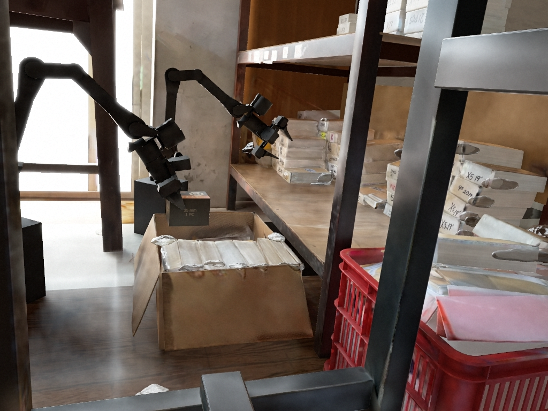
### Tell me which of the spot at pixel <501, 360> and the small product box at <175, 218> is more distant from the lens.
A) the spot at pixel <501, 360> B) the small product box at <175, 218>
B)

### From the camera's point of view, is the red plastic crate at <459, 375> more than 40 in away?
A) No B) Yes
A)

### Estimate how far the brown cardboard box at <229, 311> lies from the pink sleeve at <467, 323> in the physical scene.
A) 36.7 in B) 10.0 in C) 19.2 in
C)

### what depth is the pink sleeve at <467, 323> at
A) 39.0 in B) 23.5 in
B)

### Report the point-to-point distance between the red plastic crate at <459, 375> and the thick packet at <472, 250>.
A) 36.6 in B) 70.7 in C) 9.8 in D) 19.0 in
C)

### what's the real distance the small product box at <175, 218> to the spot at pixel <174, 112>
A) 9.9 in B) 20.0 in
B)

